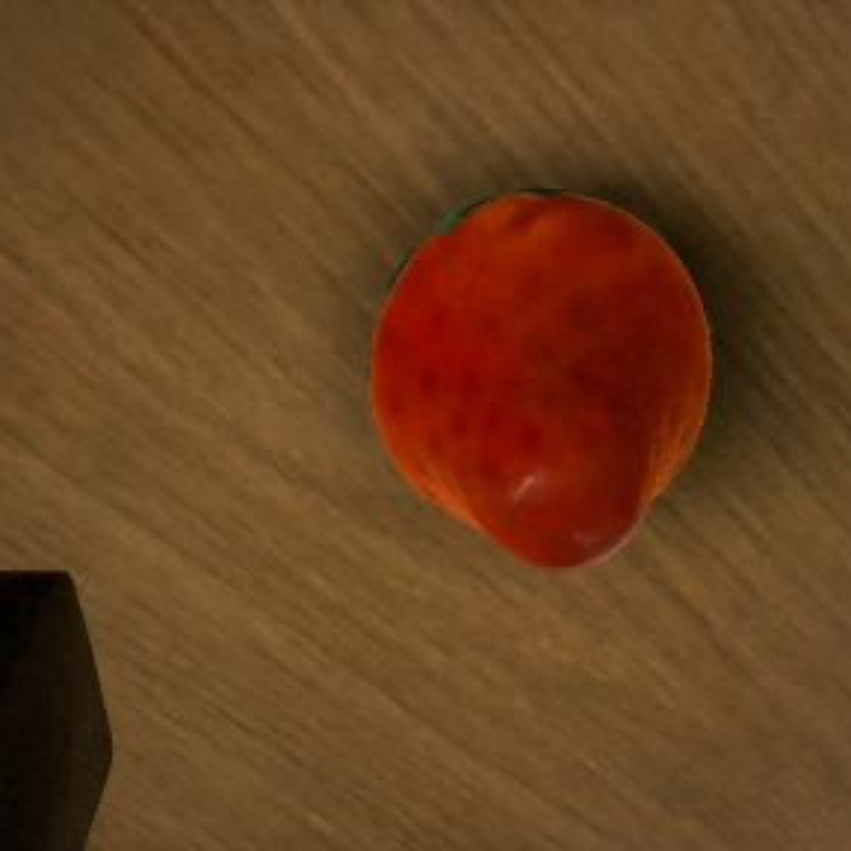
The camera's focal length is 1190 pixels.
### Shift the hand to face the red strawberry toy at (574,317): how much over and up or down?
0.1 inches right, 0.4 inches up.

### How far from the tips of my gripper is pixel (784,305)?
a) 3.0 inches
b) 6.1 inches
a) 3.0 inches

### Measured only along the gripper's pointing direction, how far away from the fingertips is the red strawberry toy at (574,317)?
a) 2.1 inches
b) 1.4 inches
b) 1.4 inches

